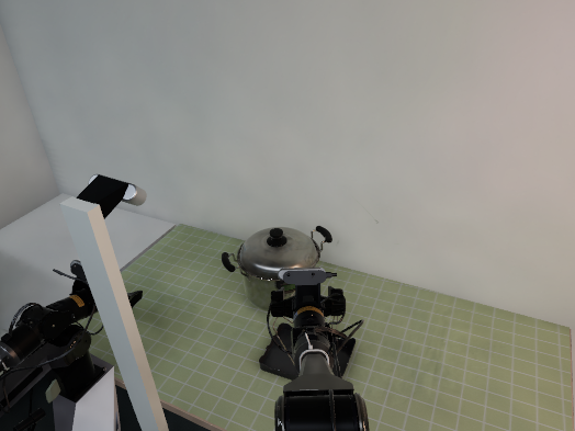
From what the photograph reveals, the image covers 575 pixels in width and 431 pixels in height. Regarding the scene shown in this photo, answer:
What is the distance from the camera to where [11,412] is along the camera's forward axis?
184.7 cm

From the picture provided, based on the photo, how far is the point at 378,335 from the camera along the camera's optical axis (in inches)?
45.03

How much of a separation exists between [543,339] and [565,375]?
0.103m

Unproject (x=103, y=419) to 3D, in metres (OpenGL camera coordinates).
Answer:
(-0.407, -0.452, -0.998)

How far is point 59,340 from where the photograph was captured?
0.948 metres

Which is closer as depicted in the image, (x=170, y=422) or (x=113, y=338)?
(x=113, y=338)

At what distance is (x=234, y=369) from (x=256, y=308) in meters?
0.203

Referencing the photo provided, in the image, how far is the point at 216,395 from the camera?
1.014m

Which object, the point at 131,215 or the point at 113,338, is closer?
the point at 113,338

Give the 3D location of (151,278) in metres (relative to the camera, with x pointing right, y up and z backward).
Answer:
(-0.411, -0.190, -1.368)

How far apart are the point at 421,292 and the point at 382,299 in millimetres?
114

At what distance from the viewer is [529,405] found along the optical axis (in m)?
0.968

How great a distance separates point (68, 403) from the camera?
3.296ft

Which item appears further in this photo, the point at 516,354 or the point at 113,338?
the point at 516,354

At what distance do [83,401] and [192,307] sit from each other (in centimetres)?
35.3

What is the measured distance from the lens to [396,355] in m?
1.088

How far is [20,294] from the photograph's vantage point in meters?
1.338
